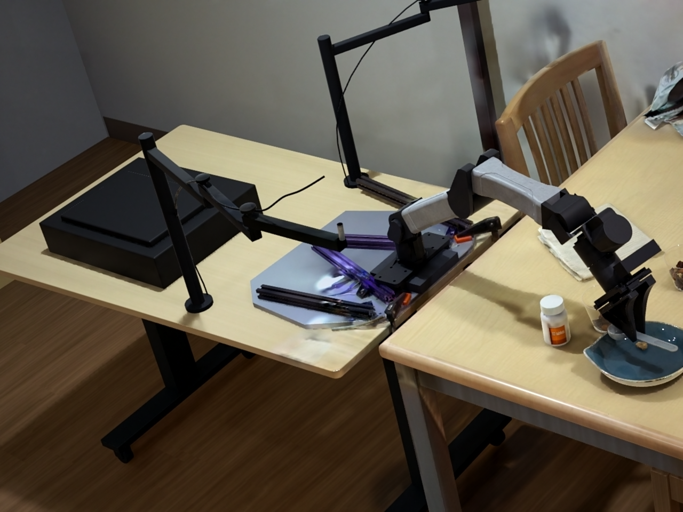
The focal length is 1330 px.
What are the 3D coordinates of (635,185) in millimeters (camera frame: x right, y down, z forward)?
(665, -160, 2995)

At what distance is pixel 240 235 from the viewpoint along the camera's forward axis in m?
3.25

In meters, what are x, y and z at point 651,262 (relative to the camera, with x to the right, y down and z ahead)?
(0.638, 0.014, 2.726)

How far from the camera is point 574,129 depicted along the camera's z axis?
3438mm

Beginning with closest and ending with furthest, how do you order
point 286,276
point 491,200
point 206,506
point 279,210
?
point 491,200 < point 286,276 < point 279,210 < point 206,506

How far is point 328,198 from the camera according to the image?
332.1 centimetres

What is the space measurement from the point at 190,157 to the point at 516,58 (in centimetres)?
101.3

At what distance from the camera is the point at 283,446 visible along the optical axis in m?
3.69

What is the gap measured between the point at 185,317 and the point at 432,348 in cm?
64.4

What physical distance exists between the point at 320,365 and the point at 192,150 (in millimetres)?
1185

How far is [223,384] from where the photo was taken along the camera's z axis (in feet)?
13.13

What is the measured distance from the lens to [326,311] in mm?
2861

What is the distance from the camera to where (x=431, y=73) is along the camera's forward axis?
4.18 m

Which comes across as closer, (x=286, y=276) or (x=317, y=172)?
(x=286, y=276)

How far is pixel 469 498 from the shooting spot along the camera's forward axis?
336.2 cm

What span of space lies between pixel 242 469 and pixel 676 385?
5.171ft

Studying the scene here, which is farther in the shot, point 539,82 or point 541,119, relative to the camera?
point 541,119
